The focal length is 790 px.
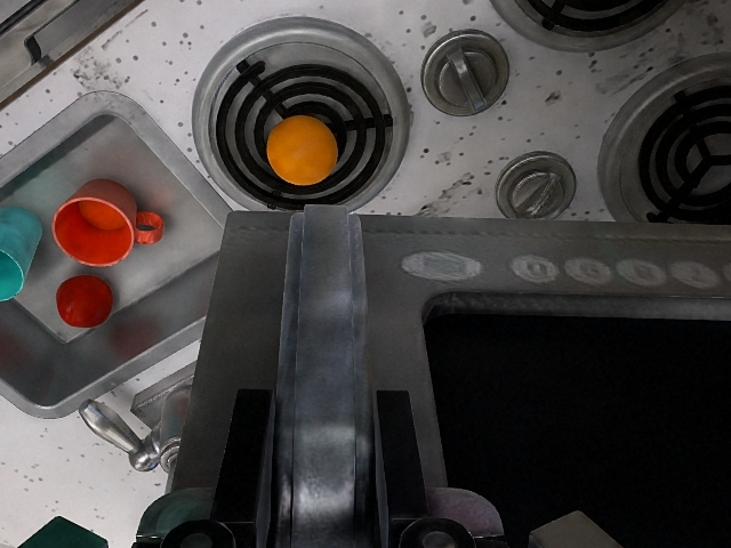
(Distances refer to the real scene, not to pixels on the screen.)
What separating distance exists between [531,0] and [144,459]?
41.5cm

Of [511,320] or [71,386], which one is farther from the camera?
[71,386]

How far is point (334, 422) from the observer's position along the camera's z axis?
0.143m

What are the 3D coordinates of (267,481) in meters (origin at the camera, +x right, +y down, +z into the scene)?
(-0.017, 0.037, 0.141)

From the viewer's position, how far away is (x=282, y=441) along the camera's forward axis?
0.466 ft

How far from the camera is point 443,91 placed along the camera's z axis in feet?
1.564

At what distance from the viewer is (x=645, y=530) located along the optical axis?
177 millimetres

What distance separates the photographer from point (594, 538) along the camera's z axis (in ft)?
0.365

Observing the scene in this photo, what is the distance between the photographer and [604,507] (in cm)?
18.1

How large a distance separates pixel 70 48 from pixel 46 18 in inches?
4.86

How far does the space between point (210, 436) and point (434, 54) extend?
0.344 m

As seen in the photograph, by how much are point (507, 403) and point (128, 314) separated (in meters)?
0.497

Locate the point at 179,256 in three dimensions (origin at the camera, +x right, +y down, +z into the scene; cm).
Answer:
(-14.8, -1.4, 62.8)

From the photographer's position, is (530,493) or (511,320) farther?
(511,320)

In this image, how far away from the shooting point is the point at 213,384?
0.194 metres

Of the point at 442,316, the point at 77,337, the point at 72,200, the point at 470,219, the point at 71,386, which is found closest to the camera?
the point at 442,316

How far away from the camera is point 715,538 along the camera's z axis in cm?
17.6
